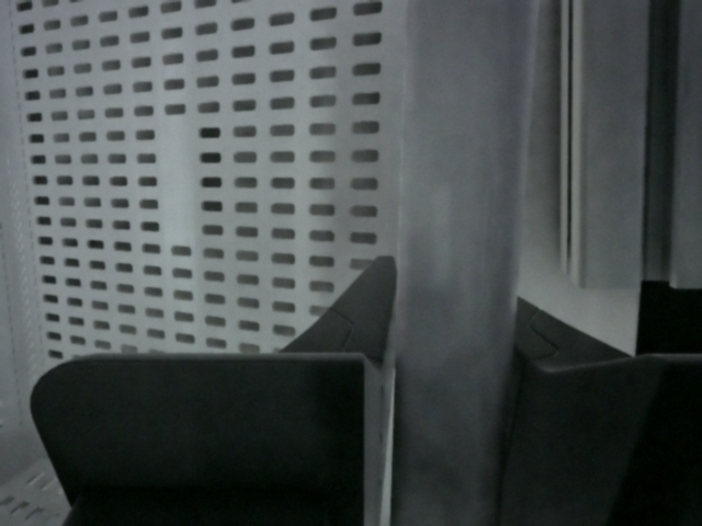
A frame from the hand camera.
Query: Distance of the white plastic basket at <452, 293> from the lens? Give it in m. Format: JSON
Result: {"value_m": 0.058}
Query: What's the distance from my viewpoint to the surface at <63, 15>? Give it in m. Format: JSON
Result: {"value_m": 0.202}
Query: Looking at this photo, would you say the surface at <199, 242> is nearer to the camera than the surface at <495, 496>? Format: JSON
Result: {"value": false}
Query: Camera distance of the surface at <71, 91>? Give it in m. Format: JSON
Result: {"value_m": 0.206}
